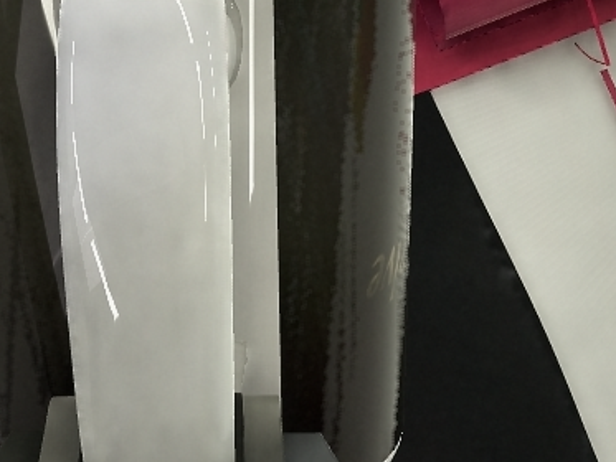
Between the surface at x=436, y=231 and the surface at x=111, y=235, the one more in the foreground is the surface at x=111, y=235.
Of the pair the surface at x=615, y=413 and the surface at x=18, y=274, the one farther out is the surface at x=615, y=413.
The surface at x=496, y=249 is at a depth of 11 inches.
The surface at x=25, y=286 sits 5 inches from the camera.
